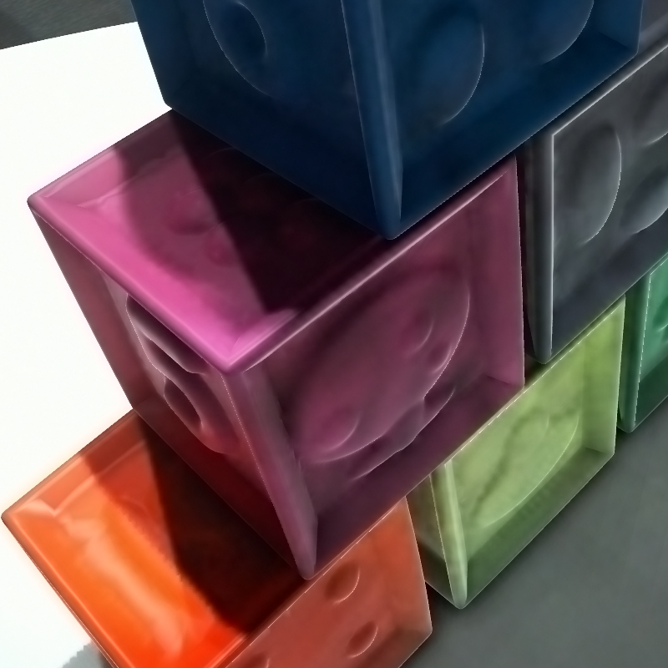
Q: What's the depth to the spot at pixel x=348, y=476? Roughly is fine.
A: Approximately 0.15 metres
Q: How far is the spot at pixel x=2, y=391 from where the picture was taken? Roughly is fine.
A: Approximately 0.27 metres
Q: How far into the scene is the spot at pixel x=51, y=502, counting from the camera? Roughly is fine.
A: Approximately 0.18 metres
Q: How much is the distance from the spot at pixel x=51, y=502 to the spot at pixel x=621, y=556? Roughly is fine.
A: Approximately 0.12 metres
Q: Compute the depth of the spot at pixel x=480, y=126 in camera coordinates. Roughly is fine.
A: Approximately 0.13 metres
Q: Measure how far the spot at pixel x=11, y=299 and the spot at pixel x=348, y=476 are from each other. Roughly is fine.
A: Approximately 0.18 metres
Q: Of the spot at pixel x=621, y=556 and the spot at pixel x=227, y=139, which sits deeper in the scene?
A: The spot at pixel x=621, y=556
Q: Need depth of the spot at pixel x=11, y=299 from the camera. Roughly is fine.
A: Approximately 0.29 metres
